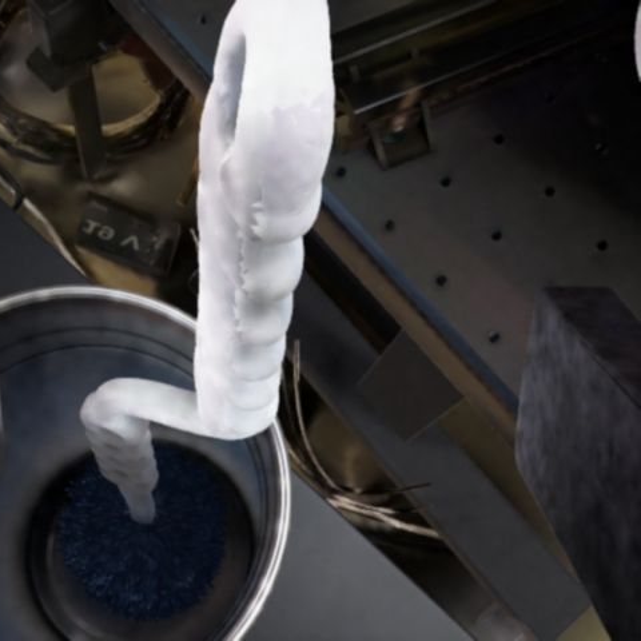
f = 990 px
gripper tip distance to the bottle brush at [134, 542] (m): 0.233
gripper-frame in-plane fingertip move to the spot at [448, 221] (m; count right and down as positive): 0.091, 0.077
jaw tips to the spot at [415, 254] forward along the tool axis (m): 0.280
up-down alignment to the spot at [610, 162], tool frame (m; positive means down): 0.057
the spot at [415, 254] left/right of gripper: right
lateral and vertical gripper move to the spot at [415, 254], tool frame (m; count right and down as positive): 0.077, 0.088
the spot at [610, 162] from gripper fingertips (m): 0.352
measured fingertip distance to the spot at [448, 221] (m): 0.313
